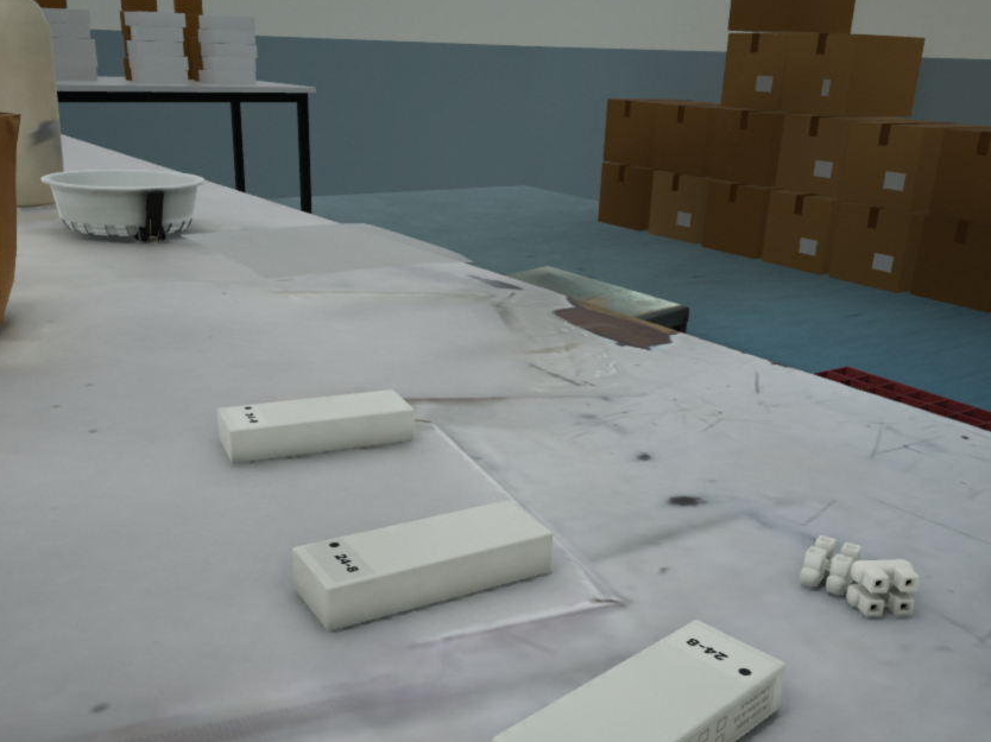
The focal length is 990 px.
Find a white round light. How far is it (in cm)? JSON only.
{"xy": [150, 209], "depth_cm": 99.4}
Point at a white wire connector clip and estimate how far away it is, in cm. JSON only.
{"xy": [888, 578], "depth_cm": 36.9}
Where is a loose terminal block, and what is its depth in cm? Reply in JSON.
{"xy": [827, 563], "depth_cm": 40.0}
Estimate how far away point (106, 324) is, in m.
0.722
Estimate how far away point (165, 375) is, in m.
0.617
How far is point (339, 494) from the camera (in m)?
0.463
